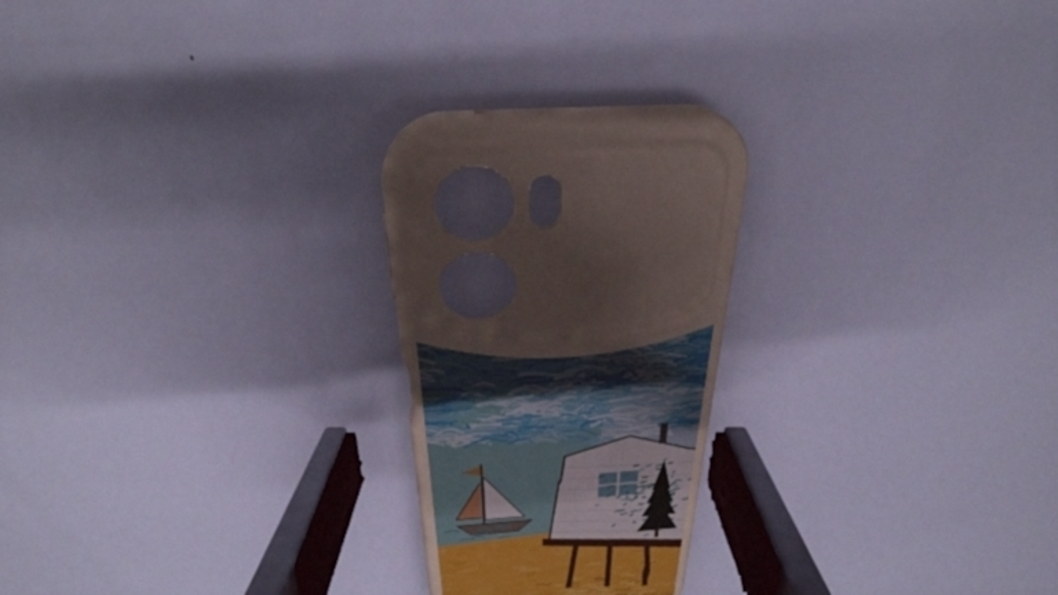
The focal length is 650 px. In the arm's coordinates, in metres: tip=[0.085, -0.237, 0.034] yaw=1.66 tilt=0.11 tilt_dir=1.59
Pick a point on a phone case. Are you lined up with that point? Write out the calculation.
Phone case: at (528, 502)
Where the gripper would land: (530, 430)
Gap right in the image ≈ -0.001 m
Gap up in the image ≈ -0.026 m
Image right, in the arm's axes = (cos(yaw), sin(yaw)) = (cos(1.66), sin(1.66)) = (-0.089, 0.996)
Image up, in the arm's axes = (-sin(yaw), cos(yaw)) = (-0.996, -0.089)
Move = gap right * image right + gap up * image up = -0.001 * (-0.089, 0.996) + (-0.026) * (-0.996, -0.089) = (0.026, 0.001) m
Target = tip + move = (0.085, -0.237) + (0.026, 0.001) = (0.111, -0.236) m
Length of the move = sqrt(0.026^2 + 0.001^2) = 0.026 m
Lined up (within 0.02 m)? 0.026 >= 0.02, so no
